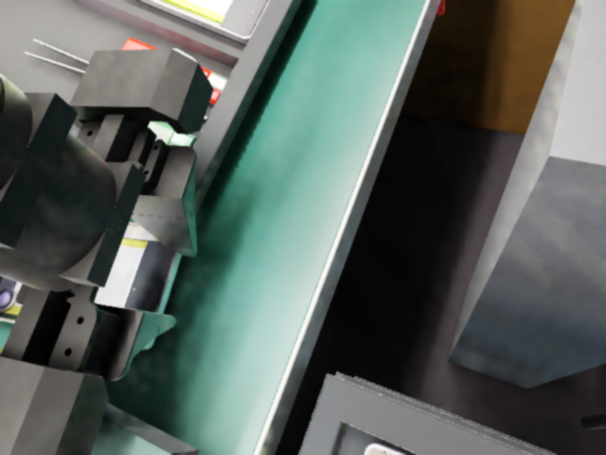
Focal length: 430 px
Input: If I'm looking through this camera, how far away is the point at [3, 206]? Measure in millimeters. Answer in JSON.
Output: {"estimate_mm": 120}
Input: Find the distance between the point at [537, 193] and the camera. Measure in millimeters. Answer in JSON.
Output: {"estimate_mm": 225}
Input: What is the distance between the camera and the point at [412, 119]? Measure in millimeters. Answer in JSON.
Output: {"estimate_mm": 1068}
